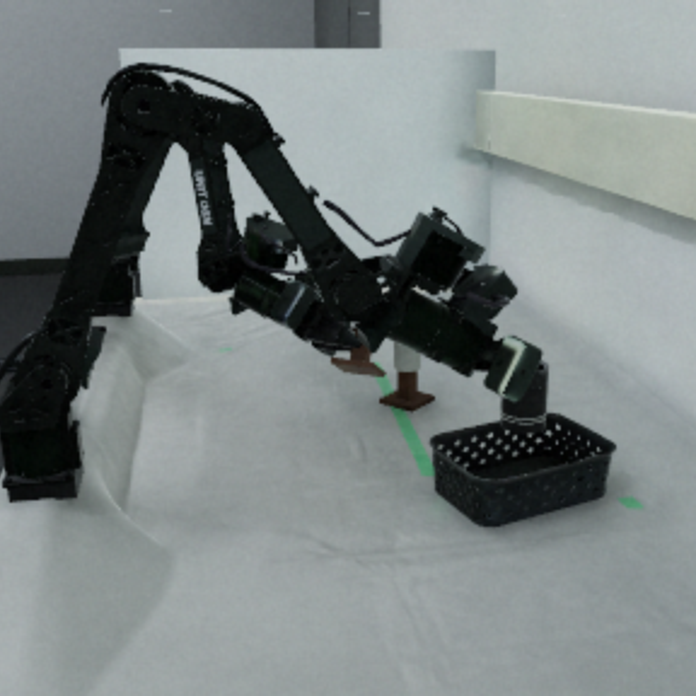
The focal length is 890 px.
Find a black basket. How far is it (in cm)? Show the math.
Location: (486, 489)
Opposite edges: (435, 486), (615, 450)
Size in the image = √((615 - 435)² + (486 - 450)²) = 184 px
Physical size ≈ 21.4 cm
Depth = focal length × physical size / size in the image = 890 × 21.4 / 184 = 103.5 cm
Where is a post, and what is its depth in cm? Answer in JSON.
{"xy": [358, 363], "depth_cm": 116.9}
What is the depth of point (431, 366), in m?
1.48
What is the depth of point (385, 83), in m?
1.88
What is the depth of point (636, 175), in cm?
123.6
